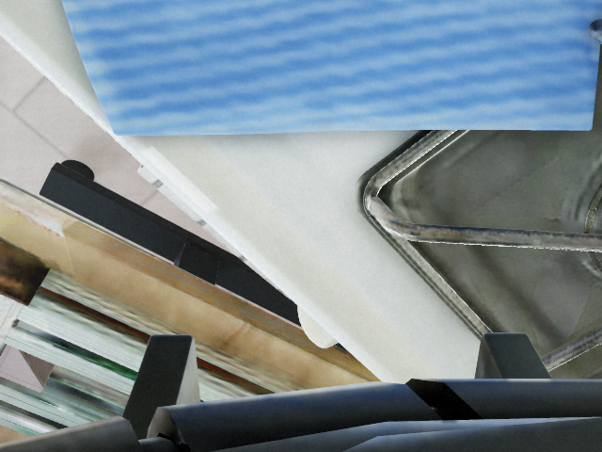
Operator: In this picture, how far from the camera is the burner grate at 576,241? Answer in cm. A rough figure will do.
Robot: Approximately 23 cm
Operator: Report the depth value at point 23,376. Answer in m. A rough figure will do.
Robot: Approximately 0.41 m
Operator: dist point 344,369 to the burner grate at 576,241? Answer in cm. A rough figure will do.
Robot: Approximately 26 cm
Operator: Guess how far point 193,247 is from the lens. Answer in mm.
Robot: Approximately 1228 mm
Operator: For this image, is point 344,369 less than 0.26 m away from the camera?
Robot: Nope
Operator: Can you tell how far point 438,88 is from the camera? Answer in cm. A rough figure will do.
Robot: Approximately 23 cm
